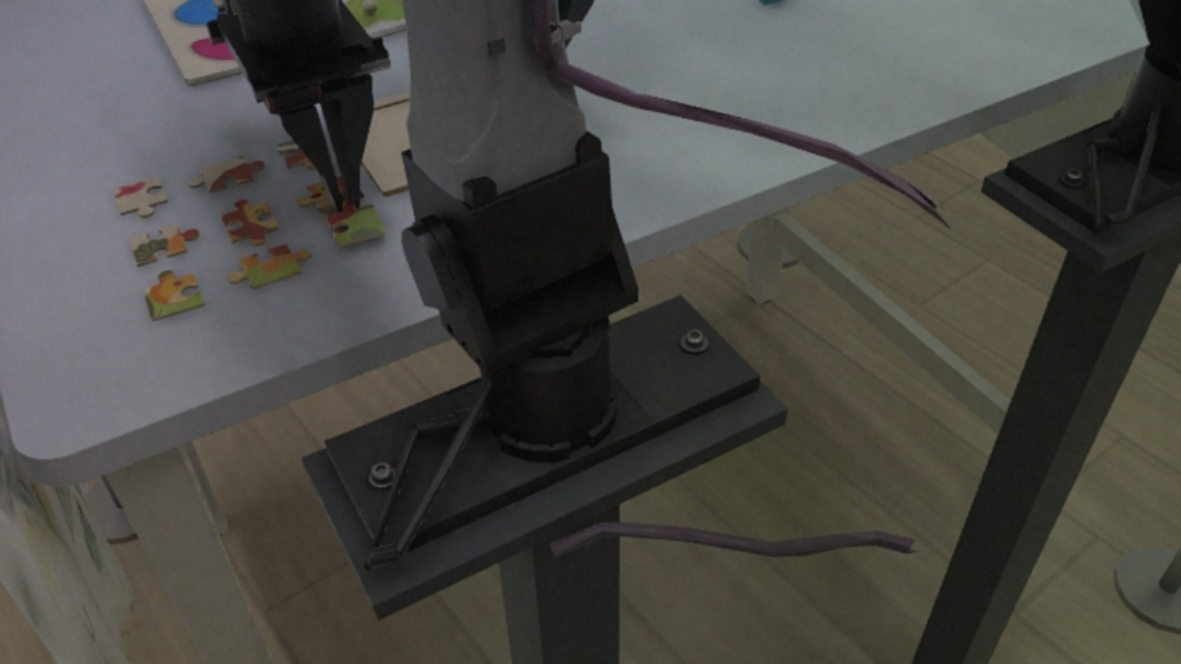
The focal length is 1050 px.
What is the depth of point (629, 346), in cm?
55.4
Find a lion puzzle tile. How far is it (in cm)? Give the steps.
Position in the image: (282, 257)
Opposite edges: (227, 280), (310, 253)
Apparent size = sqrt((310 - 227)^2 + (280 - 253)^2) = 87 px
Actual size: about 5.0 cm
Depth = focal length * actual size / apparent size = 1050 * 5.0 / 87 = 60.3 cm
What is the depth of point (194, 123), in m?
0.748
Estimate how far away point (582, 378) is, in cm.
47.3
